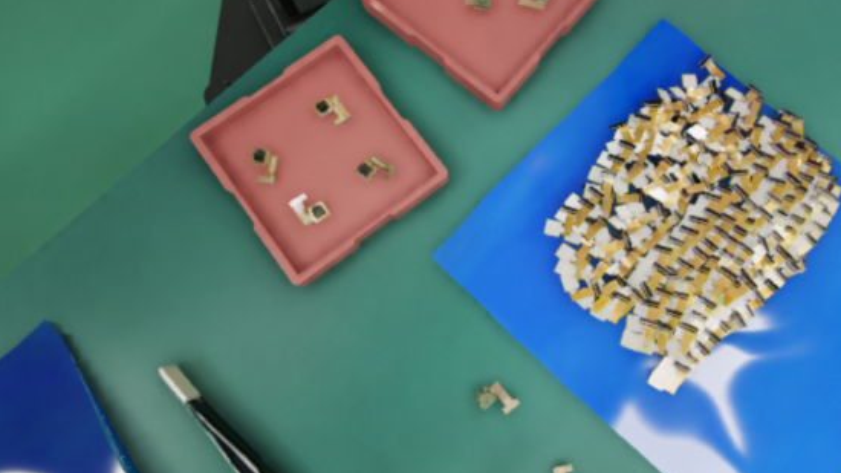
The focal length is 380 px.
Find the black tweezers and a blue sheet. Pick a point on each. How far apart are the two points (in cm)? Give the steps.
Black tweezers: at (230, 443), depth ≈ 18.2 cm
Blue sheet: at (768, 303), depth ≈ 20.1 cm
Gap in the image plane ≈ 28.1 cm
Depth gap = 20.1 - 18.2 = 1.9 cm
Straight-line distance = √(gap in the image plane² + depth gap²) = √(28.1² + 1.9²) = 28.2 cm
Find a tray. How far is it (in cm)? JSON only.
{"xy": [470, 46], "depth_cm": 21.5}
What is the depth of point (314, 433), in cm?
19.2
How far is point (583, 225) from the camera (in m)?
0.20
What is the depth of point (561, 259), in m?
0.20
